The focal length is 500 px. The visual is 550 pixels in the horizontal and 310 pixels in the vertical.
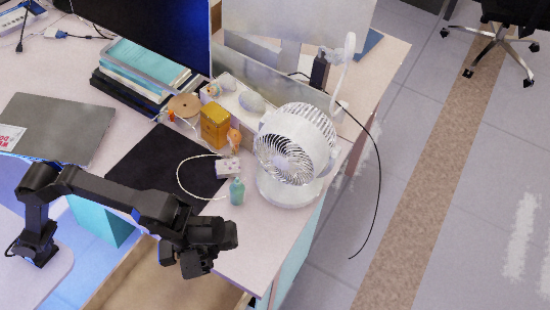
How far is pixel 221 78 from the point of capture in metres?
1.528

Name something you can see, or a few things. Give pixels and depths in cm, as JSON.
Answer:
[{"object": "fan", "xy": [292, 183], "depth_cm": 138.2}, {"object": "gray laptop", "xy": [14, 134], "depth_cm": 151.6}]

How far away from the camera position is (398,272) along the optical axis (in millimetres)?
2188

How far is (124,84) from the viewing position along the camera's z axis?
162.8 cm

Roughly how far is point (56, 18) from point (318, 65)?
1005 mm

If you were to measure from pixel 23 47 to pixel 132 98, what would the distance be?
0.478 m

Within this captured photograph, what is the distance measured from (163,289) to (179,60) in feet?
2.206

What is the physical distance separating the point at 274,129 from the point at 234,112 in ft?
0.884

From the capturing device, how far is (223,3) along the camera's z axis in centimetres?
157.7

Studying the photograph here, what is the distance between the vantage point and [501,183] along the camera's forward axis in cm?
251.0

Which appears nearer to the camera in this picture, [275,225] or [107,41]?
[275,225]

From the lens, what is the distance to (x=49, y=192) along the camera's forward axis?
986 millimetres

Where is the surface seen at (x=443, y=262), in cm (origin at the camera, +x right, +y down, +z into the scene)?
(75.1, 47.2, 223.3)

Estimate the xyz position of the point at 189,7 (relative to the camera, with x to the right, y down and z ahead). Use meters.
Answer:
(-0.226, -0.395, 1.320)

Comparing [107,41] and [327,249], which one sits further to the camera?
[327,249]

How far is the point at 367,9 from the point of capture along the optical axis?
58.80 inches

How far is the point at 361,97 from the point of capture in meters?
1.749

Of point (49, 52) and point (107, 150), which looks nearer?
point (107, 150)
